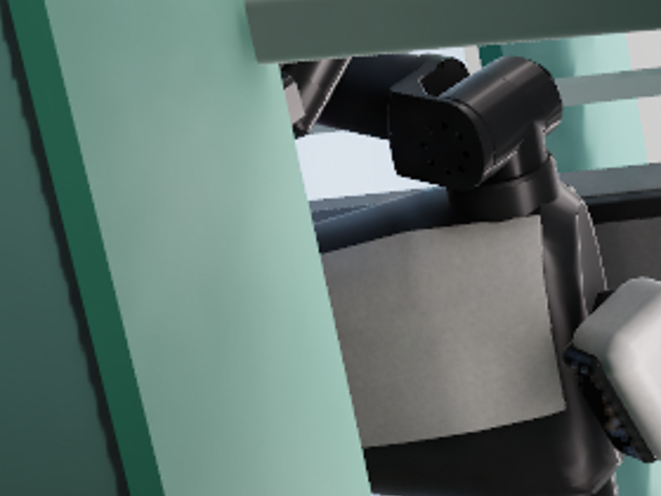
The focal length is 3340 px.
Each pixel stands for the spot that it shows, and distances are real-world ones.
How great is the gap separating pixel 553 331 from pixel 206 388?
721mm

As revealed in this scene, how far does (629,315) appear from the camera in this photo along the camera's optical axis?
2985mm

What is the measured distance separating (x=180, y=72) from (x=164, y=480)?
1.023 feet

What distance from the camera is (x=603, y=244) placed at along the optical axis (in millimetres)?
3273

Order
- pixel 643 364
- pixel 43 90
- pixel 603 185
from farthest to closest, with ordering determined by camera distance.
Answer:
1. pixel 603 185
2. pixel 643 364
3. pixel 43 90

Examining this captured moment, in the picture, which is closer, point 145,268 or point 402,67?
point 145,268

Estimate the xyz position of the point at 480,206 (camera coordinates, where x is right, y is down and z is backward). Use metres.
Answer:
(0.137, -0.038, -3.070)

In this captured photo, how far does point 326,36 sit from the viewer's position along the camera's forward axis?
2.579 m

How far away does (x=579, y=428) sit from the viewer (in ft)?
10.185

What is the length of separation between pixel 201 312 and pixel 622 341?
65.7 centimetres

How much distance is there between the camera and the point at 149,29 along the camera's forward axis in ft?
7.744

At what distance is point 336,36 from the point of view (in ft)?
8.455

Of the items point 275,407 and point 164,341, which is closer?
point 164,341

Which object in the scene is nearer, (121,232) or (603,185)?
(121,232)

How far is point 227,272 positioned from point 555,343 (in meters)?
0.656

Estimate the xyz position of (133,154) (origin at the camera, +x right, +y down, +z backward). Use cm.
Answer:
(-13.6, -6.4, -230.1)

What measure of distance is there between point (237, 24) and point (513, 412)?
26.19 inches

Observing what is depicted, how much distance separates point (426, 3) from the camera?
8.366 ft

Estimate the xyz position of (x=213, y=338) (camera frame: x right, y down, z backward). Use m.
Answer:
(-0.085, 0.066, -2.432)

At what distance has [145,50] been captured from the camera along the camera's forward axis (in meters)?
2.346

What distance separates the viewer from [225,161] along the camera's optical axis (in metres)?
2.499

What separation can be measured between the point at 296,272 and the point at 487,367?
46.9 cm

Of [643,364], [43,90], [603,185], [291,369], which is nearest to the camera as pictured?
[43,90]
